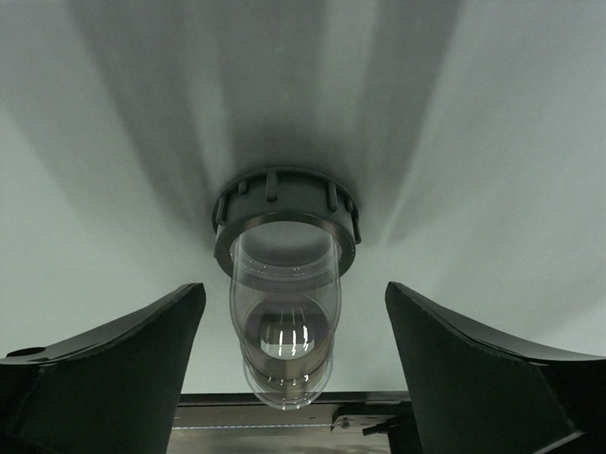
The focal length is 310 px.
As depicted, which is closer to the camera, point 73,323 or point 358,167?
point 358,167

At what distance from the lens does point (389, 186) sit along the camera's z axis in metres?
0.134

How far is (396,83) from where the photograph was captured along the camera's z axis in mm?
102

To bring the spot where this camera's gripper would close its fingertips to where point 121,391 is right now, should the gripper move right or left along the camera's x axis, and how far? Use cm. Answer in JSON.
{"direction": "left", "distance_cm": 4.5}

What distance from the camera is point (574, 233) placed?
0.531 ft

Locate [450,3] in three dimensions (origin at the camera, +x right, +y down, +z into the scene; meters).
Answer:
(0.041, -0.062, 0.086)

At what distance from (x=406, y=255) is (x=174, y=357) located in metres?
0.123

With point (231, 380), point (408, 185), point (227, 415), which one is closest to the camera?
point (408, 185)

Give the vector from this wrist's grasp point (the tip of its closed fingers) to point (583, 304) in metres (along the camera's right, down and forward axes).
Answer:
(0.202, 0.031, 0.078)

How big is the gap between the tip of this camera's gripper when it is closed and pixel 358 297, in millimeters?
75

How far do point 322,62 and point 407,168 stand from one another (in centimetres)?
5.5

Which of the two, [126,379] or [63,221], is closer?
[126,379]

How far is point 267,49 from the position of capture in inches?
3.68

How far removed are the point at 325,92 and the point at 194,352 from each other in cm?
23.7

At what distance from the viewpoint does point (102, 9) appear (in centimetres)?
8.5

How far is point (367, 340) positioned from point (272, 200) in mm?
185

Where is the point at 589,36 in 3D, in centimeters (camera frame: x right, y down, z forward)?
(8.7, -5.8, 9.4)

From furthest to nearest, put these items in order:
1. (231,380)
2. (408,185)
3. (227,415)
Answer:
1. (227,415)
2. (231,380)
3. (408,185)

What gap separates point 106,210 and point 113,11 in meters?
0.083

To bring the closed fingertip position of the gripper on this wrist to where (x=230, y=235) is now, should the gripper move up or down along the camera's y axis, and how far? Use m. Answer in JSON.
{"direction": "up", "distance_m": 0.021}

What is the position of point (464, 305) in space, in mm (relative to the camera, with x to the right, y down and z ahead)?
(112, 54, 215)

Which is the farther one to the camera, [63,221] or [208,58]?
[63,221]

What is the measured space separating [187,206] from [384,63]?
0.097 meters

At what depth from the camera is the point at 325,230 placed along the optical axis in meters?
0.121

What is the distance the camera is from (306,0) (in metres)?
0.085

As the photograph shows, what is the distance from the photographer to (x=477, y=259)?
17.6cm

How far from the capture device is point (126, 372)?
0.275 ft
